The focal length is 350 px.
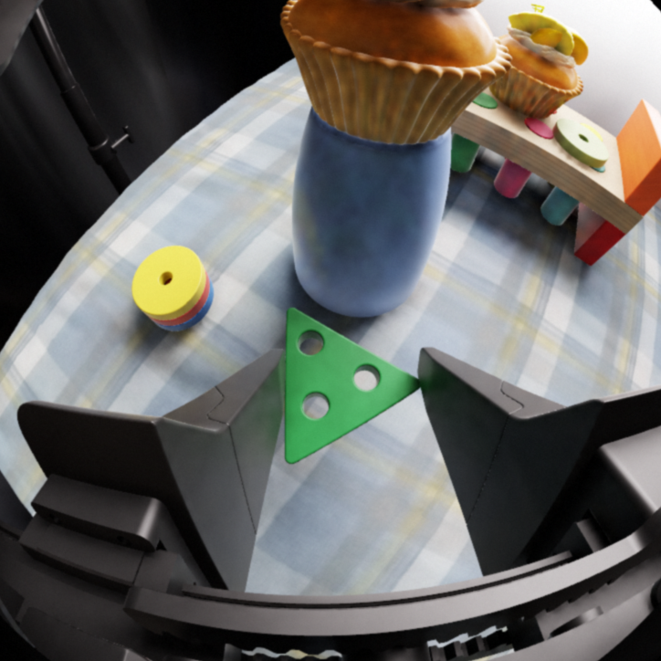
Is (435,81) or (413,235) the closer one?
(435,81)

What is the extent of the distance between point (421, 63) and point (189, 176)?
21.7cm

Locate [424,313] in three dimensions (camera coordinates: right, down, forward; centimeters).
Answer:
(5.3, -0.9, 19.1)

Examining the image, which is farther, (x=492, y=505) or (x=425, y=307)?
(x=425, y=307)

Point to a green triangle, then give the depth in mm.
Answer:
(324, 380), 111 mm

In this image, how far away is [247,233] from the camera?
21.0 cm

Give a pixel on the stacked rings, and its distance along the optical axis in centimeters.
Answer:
(160, 269), 17.2 centimeters

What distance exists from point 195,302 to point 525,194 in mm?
253

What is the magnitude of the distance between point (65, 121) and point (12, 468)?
494 mm

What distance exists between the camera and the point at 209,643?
2.8 centimetres

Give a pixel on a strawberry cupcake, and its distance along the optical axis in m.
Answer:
[420,23], 0.056 m

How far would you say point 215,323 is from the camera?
0.617 feet

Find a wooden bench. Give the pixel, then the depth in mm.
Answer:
(599, 196), 161 mm

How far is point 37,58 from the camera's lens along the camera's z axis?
0.783 ft

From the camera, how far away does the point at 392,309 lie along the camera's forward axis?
0.190 meters

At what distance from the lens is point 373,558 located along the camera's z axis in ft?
0.476

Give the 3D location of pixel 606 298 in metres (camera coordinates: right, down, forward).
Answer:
(0.206, -0.021, 0.200)

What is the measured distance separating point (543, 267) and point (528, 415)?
19.4cm

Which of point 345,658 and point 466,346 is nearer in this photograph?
point 345,658

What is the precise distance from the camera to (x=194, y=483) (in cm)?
4.6

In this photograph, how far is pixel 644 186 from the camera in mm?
133
